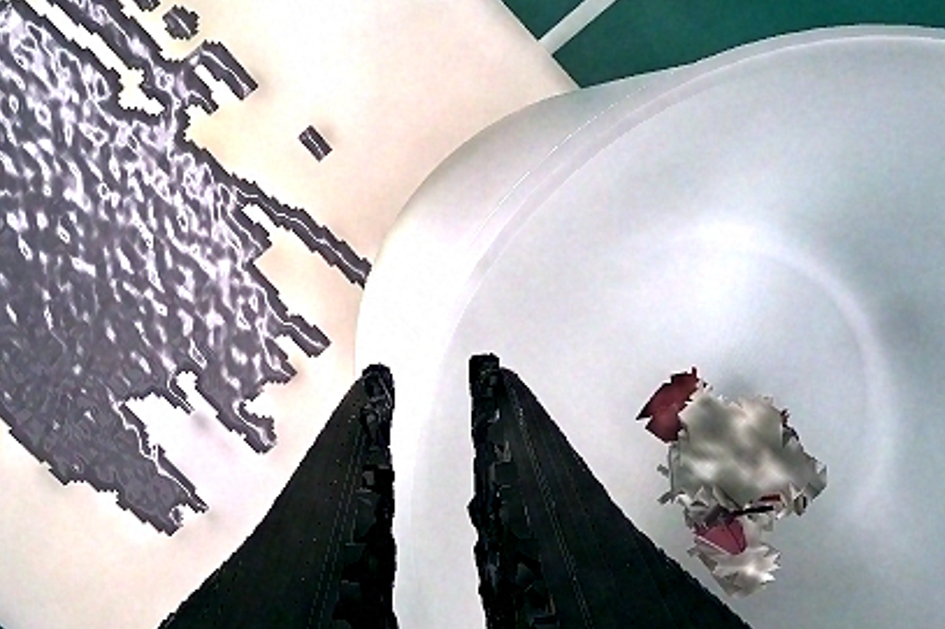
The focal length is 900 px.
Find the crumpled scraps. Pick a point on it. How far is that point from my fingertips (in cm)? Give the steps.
Where the fingertips would meet: at (438, 408), depth ≈ 10.0 cm
Crumpled scraps: at (732, 451), depth ≈ 10.4 cm
Ahead = object depth − fingertip depth = 10.4 − 10.0 = 0.4 cm
Right of the fingertips ≈ 3.4 cm
Down from the fingertips ≈ 0.6 cm
Straight-line distance = √(ahead² + right² + down²) = √(0.4² + 3.4² + 0.6²) = 3.5 cm
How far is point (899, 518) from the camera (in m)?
0.113
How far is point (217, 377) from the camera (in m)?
0.176
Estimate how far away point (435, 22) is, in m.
0.172
